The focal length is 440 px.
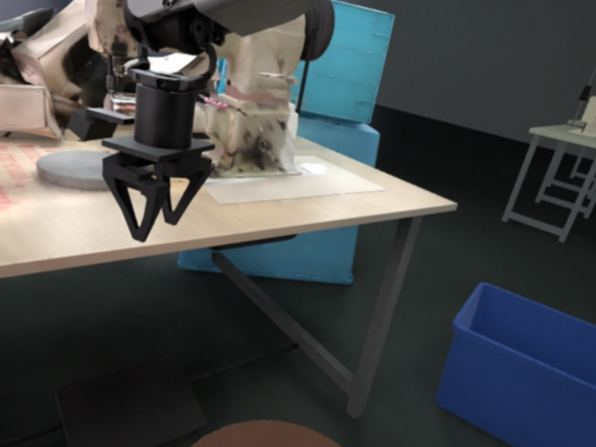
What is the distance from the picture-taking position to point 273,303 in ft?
5.663

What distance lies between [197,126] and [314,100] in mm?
921

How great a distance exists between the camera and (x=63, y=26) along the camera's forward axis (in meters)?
1.086

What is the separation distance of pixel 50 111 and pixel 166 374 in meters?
0.778

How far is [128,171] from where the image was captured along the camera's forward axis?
42.0 centimetres

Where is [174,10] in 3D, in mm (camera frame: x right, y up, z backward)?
(-103, 177, -374)

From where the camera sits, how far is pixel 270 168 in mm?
1072

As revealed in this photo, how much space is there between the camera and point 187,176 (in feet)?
1.634

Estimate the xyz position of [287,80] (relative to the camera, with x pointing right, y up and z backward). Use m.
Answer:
(-0.025, 0.327, -1.030)

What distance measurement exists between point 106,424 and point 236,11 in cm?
111.5

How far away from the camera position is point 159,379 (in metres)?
1.274

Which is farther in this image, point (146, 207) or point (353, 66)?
point (353, 66)

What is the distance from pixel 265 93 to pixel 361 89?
0.904m

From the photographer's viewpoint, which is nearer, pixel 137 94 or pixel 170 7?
pixel 170 7

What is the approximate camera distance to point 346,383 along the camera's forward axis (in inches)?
55.07

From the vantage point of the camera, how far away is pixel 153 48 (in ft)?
1.368
